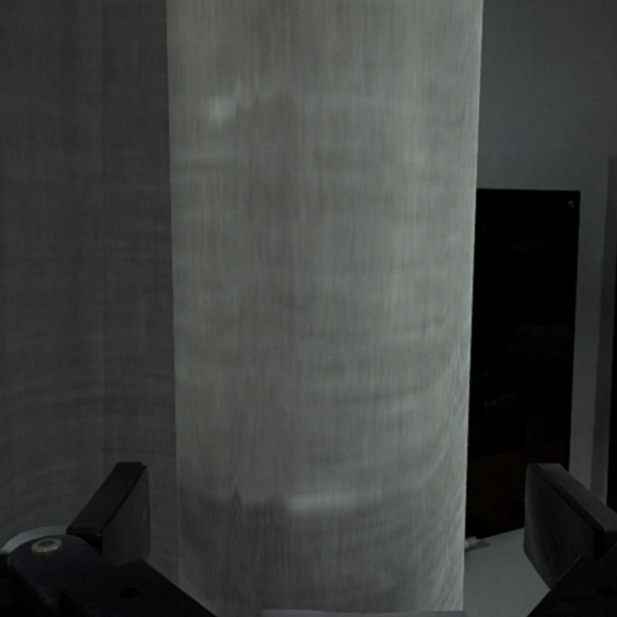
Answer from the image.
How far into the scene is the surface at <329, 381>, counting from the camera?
14.2 cm
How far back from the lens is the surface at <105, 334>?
25.4 cm
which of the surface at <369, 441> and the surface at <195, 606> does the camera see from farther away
the surface at <369, 441>
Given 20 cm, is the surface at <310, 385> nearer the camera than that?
yes
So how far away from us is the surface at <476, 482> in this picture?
175.7 cm
